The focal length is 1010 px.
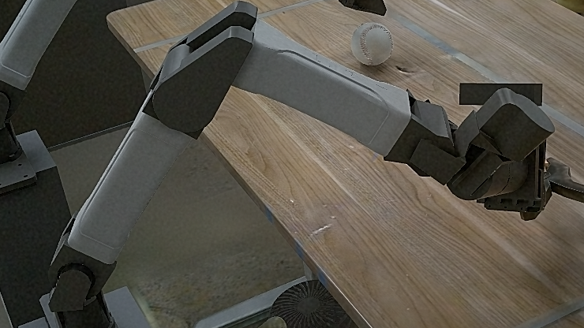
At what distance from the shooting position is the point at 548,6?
6.170ft

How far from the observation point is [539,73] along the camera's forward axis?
1.659m

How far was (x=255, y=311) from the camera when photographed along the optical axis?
2541 millimetres

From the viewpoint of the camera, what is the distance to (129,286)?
2750 mm

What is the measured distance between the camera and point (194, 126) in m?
1.019

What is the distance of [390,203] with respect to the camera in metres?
1.387

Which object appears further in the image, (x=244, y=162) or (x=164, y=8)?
(x=164, y=8)

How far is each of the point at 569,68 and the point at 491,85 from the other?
591 mm

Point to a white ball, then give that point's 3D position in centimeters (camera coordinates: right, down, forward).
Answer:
(369, 42), at (13.1, -20.5, 170.8)

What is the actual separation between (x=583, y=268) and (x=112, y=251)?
563 mm

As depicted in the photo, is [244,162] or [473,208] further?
[244,162]

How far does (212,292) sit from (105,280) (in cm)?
155.8

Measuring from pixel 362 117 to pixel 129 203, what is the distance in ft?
0.887

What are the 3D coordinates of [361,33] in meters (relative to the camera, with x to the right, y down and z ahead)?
(0.117, -0.222, 1.717)

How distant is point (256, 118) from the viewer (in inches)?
64.65

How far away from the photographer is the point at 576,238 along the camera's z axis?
1.268m

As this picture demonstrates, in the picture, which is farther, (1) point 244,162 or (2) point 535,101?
(1) point 244,162

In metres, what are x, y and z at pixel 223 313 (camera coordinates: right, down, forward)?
(-0.172, 0.377, 2.549)
